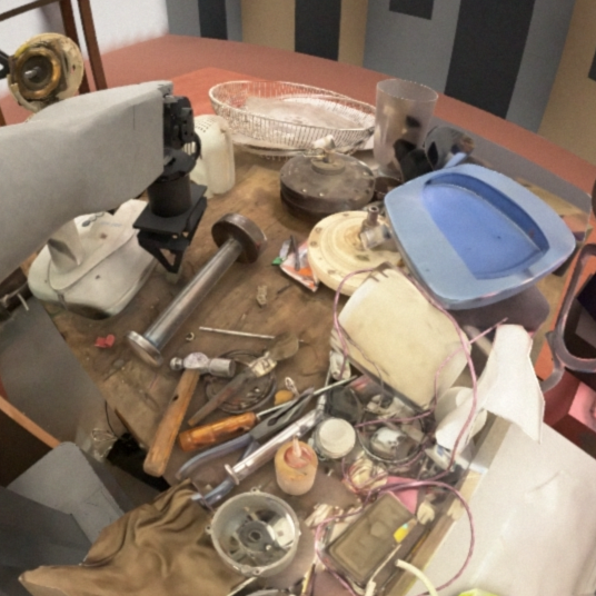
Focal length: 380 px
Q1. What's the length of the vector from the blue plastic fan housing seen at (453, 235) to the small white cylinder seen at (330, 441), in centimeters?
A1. approx. 30 cm

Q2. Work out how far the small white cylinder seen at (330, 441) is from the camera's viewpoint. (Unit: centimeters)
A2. approx. 39 cm

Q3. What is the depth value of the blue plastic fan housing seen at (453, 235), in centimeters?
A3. approx. 47 cm

